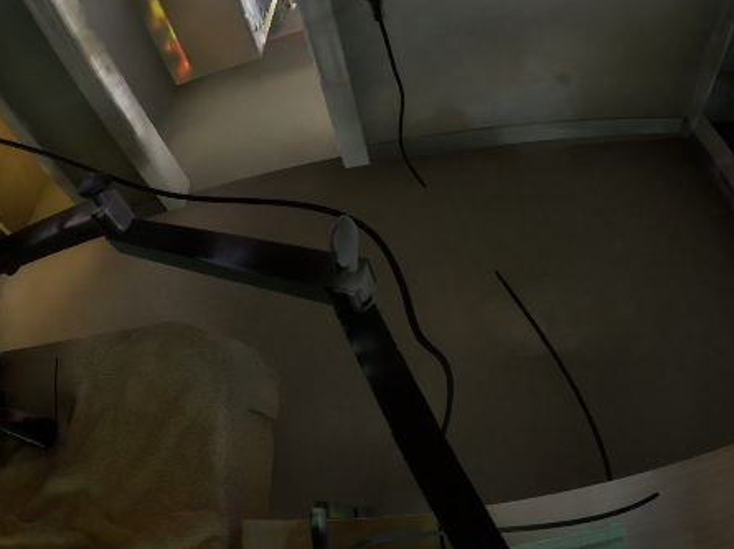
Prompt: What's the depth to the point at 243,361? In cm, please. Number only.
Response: 68.5

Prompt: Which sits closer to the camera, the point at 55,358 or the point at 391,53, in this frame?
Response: point at 55,358

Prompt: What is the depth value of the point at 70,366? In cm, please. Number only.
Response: 66.8

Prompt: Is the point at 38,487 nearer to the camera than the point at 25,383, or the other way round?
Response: point at 38,487

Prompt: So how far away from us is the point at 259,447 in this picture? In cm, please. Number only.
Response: 62.0

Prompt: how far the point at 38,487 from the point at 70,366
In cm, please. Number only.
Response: 23.5

